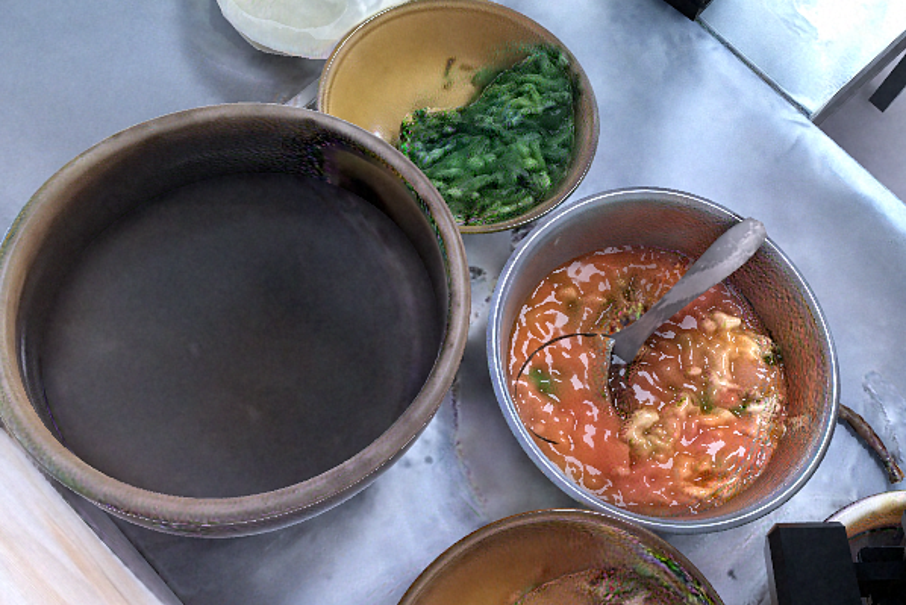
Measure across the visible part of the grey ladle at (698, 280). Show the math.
Real size ≈ 13.3 cm
Endpoints: (613, 351), (764, 227)
Size in pixels = √((764 − 613)² + (351 − 227)²) = 195 px
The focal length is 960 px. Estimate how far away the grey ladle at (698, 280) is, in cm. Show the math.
Depth = focal length × real size ÷ size in pixels = 960 × 13.3 ÷ 195 = 65.5 cm
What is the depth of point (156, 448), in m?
0.501
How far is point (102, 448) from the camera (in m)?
0.496
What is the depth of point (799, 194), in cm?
77.0
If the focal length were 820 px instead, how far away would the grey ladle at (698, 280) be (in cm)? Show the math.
Depth = focal length × real size ÷ size in pixels = 820 × 13.3 ÷ 195 = 55.9 cm
